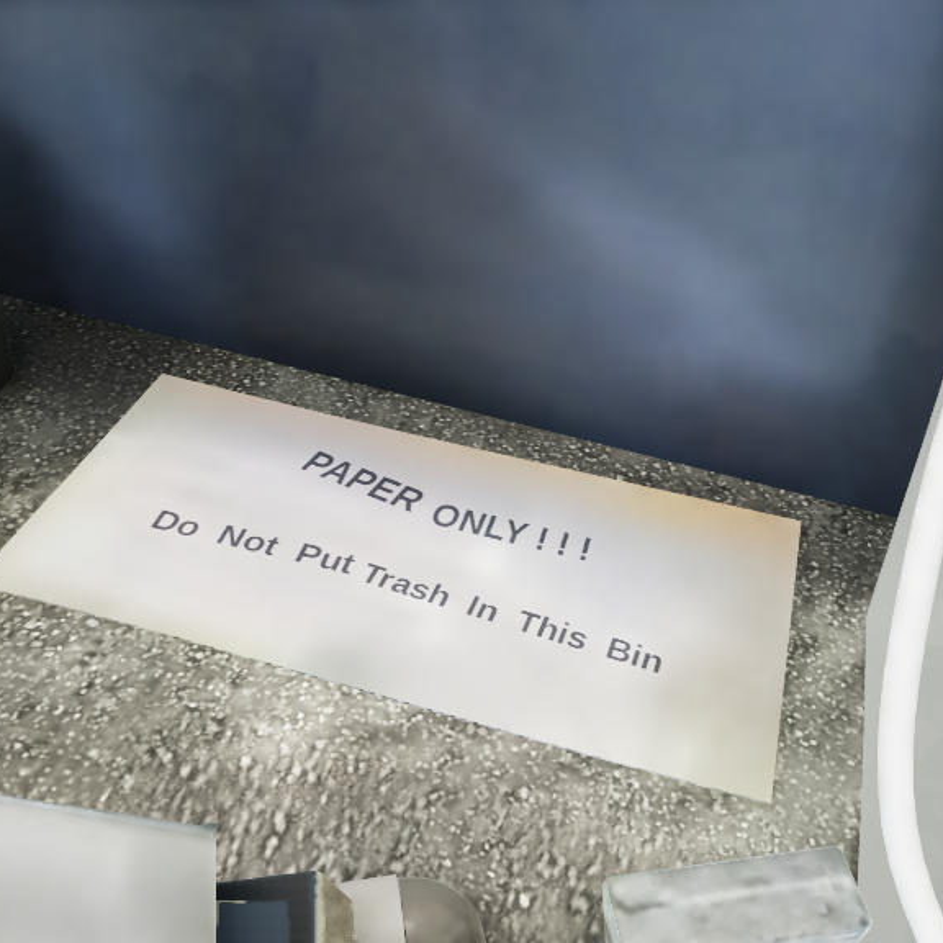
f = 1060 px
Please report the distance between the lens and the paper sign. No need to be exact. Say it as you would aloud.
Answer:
Thirty-seven centimetres.
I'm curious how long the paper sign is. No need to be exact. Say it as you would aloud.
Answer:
Twenty-seven centimetres.
